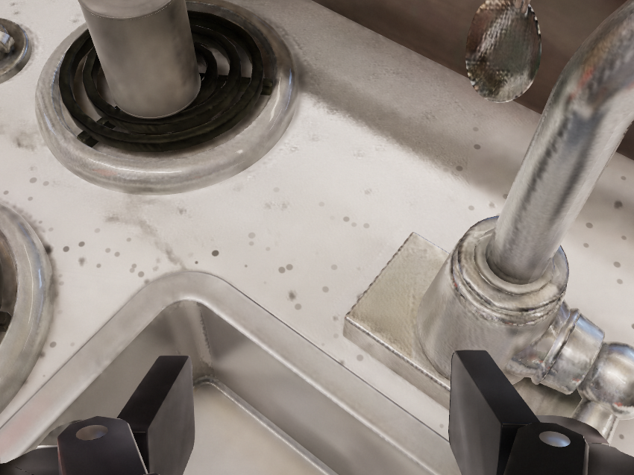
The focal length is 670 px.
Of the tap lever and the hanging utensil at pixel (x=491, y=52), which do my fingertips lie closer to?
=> the tap lever
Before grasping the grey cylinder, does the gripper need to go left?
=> yes
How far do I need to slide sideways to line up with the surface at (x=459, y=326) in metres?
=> right by 0.045 m
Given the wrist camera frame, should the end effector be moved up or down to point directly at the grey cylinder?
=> up
